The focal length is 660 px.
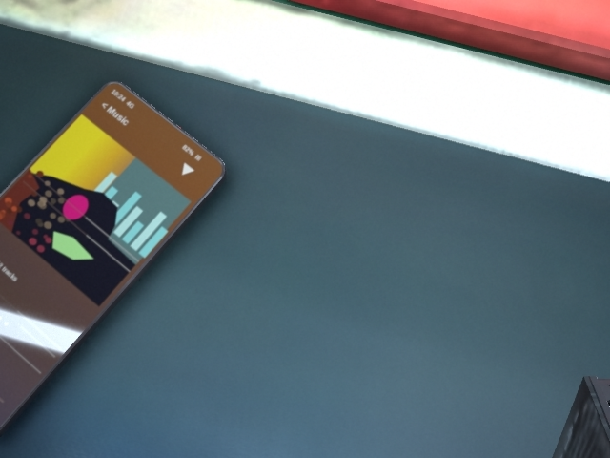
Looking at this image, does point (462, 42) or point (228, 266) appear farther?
point (462, 42)

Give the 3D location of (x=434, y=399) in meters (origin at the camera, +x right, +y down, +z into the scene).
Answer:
(0.058, 0.077, 0.299)

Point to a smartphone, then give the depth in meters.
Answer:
(128, 171), 0.315 meters

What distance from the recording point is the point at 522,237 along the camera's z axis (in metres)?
0.32

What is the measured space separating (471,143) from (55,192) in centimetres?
20.1

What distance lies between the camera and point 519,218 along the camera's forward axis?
32.0cm

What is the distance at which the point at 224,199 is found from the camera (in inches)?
12.63

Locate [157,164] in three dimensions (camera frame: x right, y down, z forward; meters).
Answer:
(-0.070, -0.031, 0.315)

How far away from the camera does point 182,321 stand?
307 mm

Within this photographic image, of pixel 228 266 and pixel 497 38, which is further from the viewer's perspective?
pixel 497 38

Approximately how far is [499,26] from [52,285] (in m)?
0.25

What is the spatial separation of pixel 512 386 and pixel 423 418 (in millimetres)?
43

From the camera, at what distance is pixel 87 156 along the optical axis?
316mm

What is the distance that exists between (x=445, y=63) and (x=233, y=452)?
21.5 centimetres

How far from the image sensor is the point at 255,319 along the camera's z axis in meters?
0.31

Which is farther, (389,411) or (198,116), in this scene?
(198,116)

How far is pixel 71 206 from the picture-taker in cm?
31.0

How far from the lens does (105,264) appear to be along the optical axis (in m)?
0.30
